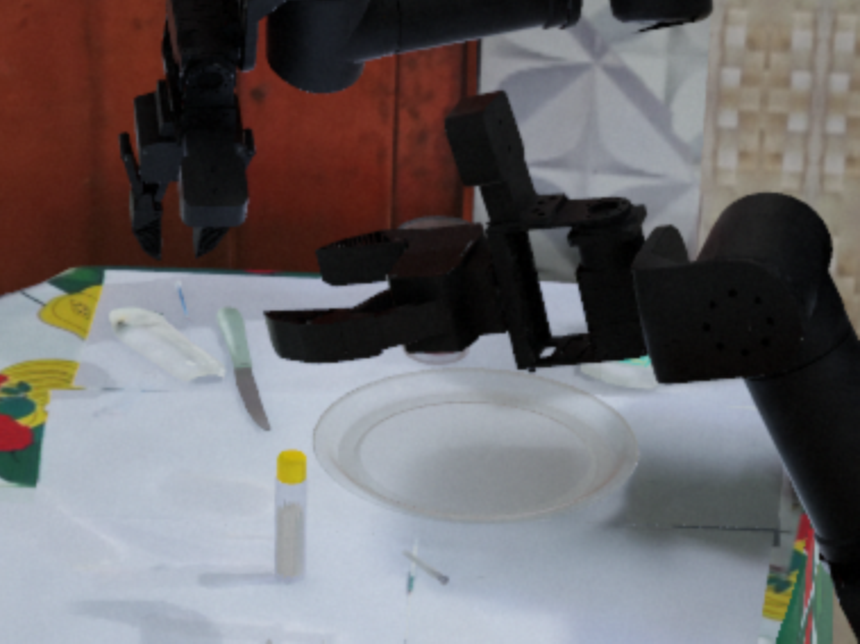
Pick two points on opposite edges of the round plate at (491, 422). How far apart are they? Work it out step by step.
Real size ≈ 23.7 cm
Edges: (313, 445), (637, 445)
Apparent size = 637 - 313 = 324 px
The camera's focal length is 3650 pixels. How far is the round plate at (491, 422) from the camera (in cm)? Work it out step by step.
Depth = focal length * real size / apparent size = 3650 * 23.7 / 324 = 267.0 cm
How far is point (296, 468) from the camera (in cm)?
247.9
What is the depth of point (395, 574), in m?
2.532
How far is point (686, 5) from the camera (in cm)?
271.4
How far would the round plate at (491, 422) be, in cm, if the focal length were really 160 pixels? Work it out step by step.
Depth = focal length * real size / apparent size = 160 * 23.7 / 324 = 11.7 cm
